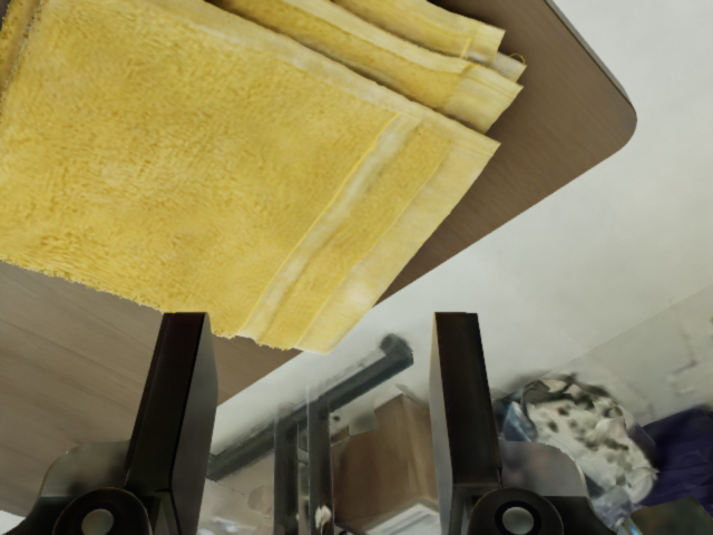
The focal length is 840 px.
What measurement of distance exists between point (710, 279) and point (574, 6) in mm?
636

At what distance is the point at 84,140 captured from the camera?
0.999 feet

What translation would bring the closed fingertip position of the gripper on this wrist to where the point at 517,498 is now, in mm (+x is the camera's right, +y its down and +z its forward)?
(27, 16, -42)

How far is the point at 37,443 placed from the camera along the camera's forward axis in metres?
0.484

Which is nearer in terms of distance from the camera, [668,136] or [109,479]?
[109,479]

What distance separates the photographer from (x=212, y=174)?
0.321 m

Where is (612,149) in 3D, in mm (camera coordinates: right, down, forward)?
(108, -50, 355)

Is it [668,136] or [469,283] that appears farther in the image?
[469,283]

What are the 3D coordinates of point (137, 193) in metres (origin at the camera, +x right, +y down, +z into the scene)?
(-0.086, -0.029, 0.330)

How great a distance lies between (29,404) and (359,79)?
0.915ft

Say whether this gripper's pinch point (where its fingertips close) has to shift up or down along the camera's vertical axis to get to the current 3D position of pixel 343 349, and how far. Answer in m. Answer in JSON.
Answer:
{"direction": "down", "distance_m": 0.139}

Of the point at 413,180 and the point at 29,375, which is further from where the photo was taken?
the point at 29,375

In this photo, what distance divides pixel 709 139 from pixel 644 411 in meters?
0.721

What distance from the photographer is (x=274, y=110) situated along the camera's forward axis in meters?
0.298

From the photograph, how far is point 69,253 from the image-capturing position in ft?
1.145

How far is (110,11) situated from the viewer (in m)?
0.259

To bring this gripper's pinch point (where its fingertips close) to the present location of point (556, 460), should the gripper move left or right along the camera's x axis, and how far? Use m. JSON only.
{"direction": "right", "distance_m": 0.035}

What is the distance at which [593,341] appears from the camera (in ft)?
5.217

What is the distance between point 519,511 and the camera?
0.108 meters

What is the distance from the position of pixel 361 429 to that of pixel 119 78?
1.533 meters

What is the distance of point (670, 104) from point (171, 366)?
1201 millimetres

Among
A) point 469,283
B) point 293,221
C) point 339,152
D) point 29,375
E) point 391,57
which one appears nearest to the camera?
point 391,57

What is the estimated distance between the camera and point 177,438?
0.398 feet

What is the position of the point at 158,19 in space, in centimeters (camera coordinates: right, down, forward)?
(-6.1, -7.7, 26.0)

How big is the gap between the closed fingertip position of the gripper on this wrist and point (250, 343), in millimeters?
285

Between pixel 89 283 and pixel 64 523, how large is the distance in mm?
268

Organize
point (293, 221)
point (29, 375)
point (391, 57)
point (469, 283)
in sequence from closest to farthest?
point (391, 57) → point (293, 221) → point (29, 375) → point (469, 283)
